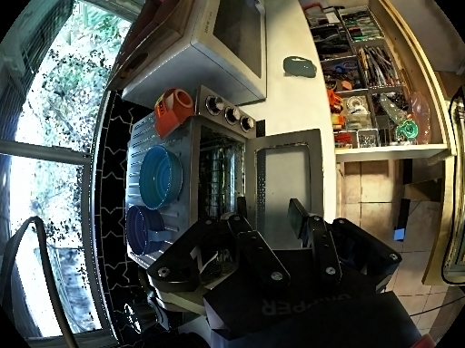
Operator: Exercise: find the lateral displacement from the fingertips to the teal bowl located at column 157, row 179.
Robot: left by 19.0 cm
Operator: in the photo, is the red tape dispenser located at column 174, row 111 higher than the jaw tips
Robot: yes
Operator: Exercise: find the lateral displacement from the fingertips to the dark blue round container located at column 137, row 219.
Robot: left by 25.3 cm
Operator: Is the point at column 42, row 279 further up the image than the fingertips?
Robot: no
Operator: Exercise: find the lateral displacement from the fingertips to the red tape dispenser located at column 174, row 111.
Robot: left by 12.8 cm
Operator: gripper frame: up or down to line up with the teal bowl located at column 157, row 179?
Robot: down
